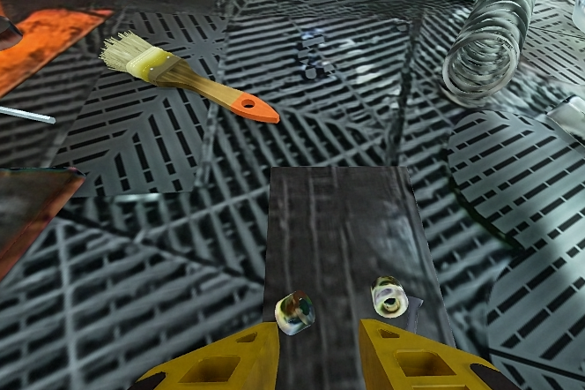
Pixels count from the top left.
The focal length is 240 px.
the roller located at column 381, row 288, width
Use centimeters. 1.8 cm
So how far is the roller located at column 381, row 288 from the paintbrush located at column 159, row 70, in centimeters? Roughly 24.9 cm in a straight line.
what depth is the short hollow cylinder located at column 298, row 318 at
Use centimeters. Estimated at 11.7 cm.
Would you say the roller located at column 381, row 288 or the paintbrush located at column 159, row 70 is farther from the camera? The paintbrush sits farther back.
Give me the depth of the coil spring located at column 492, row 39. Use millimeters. Estimated at 192 mm.
